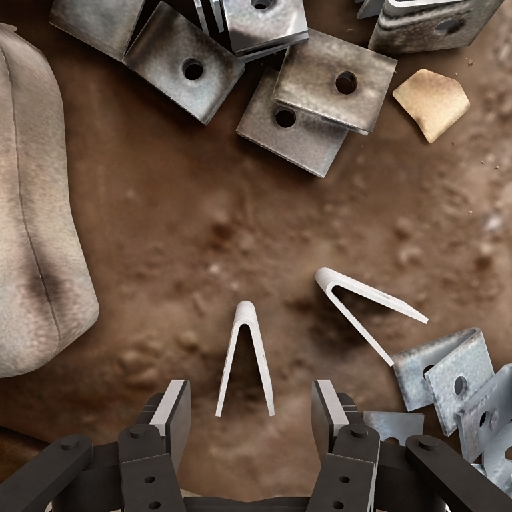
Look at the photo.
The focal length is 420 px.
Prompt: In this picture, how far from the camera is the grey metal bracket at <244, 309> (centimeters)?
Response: About 18.0 centimetres.

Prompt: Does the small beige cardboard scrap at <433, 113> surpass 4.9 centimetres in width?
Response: No.

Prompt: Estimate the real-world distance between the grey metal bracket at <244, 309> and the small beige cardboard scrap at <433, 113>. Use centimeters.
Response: About 11.6 centimetres.

